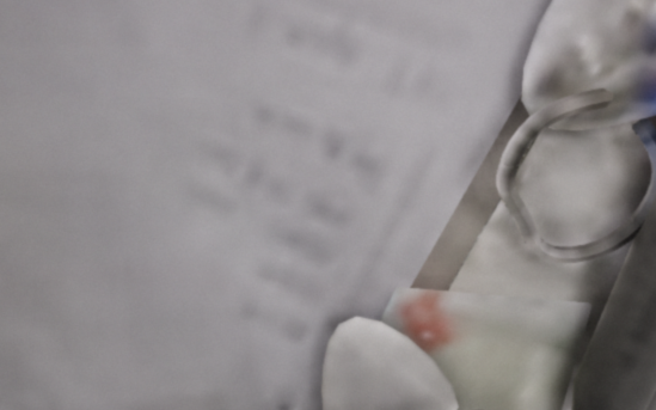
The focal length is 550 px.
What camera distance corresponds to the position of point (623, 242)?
108 mm

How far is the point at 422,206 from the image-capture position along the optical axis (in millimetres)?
114

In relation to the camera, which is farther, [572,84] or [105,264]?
[105,264]

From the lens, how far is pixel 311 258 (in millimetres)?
120

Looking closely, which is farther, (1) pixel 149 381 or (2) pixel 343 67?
(1) pixel 149 381

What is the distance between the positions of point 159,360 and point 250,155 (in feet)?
0.18

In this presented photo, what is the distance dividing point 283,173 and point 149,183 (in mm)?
28

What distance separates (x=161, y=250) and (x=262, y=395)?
4.3 centimetres

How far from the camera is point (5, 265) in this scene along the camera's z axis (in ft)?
0.41

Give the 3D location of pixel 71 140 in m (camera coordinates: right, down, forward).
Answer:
(-0.051, -0.013, 0.114)

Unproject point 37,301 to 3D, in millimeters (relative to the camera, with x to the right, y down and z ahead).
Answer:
(-65, 22, 127)

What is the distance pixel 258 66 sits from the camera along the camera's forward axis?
10.6cm

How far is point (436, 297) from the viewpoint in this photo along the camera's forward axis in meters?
0.12

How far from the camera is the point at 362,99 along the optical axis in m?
0.11

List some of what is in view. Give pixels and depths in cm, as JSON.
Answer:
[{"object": "translucent ring", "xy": [519, 215], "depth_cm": 10.5}]

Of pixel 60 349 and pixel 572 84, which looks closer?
pixel 572 84

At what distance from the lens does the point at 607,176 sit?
0.11 meters

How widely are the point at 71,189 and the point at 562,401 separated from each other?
119 millimetres
